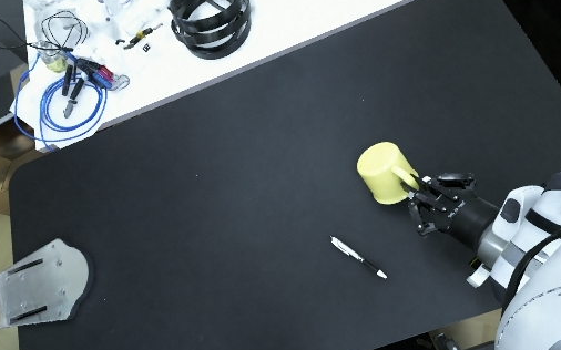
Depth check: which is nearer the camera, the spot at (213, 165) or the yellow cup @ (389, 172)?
It's the yellow cup @ (389, 172).

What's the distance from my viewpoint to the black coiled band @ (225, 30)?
The camera is 980 millimeters from the black coiled band @ (225, 30).

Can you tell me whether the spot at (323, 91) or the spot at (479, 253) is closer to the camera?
The spot at (479, 253) is nearer the lens.

